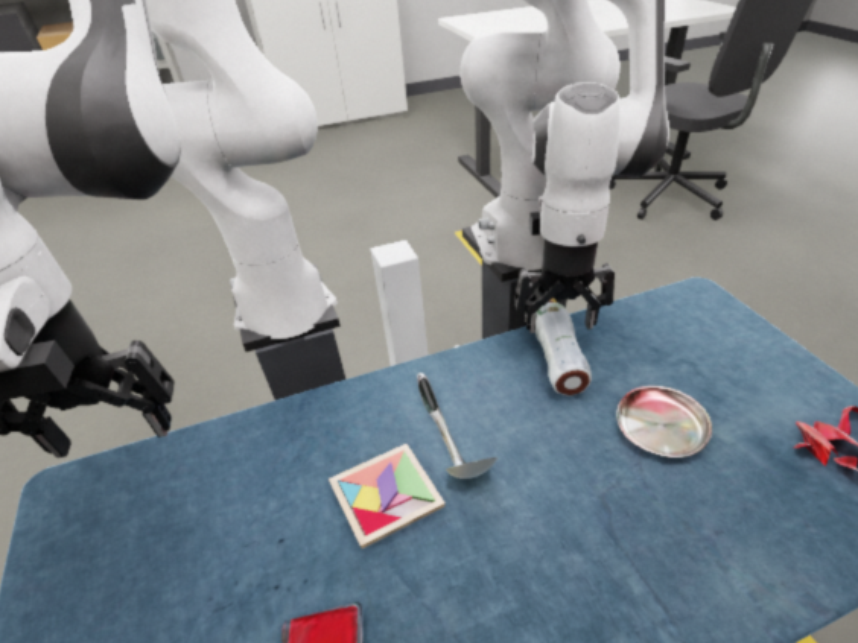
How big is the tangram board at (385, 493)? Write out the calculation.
Actual size ≈ 11.7 cm
Opposite edges: (345, 514), (425, 473)
Size in pixels = √((425 − 345)² + (514 − 473)²) = 90 px
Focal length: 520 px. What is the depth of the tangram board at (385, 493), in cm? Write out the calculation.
Distance = focal length × actual size / size in pixels = 520 × 11.7 / 90 = 67.6 cm
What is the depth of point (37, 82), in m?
0.34
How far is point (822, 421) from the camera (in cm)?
76.0
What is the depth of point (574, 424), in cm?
77.3
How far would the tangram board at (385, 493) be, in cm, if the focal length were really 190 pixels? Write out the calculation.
Distance = focal length × actual size / size in pixels = 190 × 11.7 / 90 = 24.7 cm
